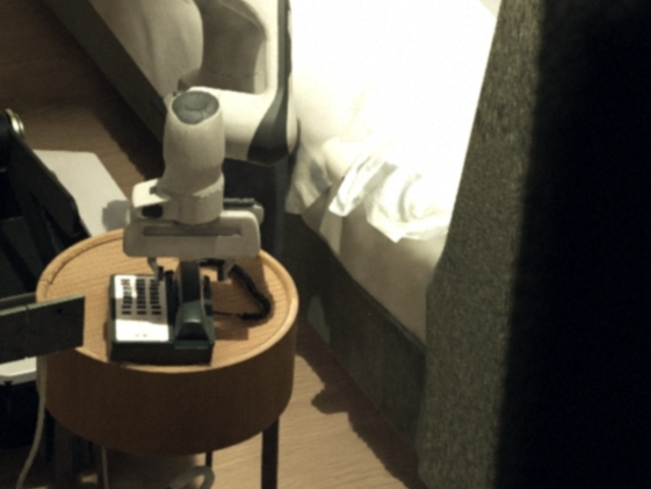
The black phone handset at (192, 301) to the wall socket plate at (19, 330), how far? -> Approx. 1.2 feet.
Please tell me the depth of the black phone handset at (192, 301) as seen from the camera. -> Approx. 14.5 feet.
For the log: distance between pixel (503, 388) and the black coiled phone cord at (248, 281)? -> Approx. 1.4 feet.
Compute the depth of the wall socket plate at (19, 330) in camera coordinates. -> Approx. 13.6 feet.
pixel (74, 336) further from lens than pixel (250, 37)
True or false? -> False.
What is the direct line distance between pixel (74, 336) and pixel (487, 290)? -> Approx. 2.4 feet.
